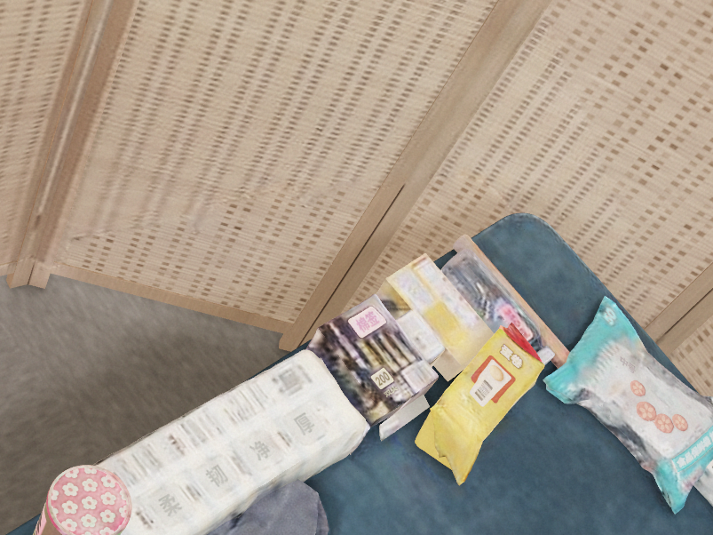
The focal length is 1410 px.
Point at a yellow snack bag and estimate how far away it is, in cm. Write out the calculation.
Location: (473, 392)
Edges: (453, 380), (503, 416)
Span in pixels = √((503 − 453)² + (416 − 380)²) = 62 px
Physical span ≈ 6.9 cm
Distance from the camera = focal length × physical span / span in pixels = 1410 × 6.9 / 62 = 156.9 cm
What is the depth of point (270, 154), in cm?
214.9
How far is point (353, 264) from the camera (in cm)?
237.3
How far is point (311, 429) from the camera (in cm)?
152.1
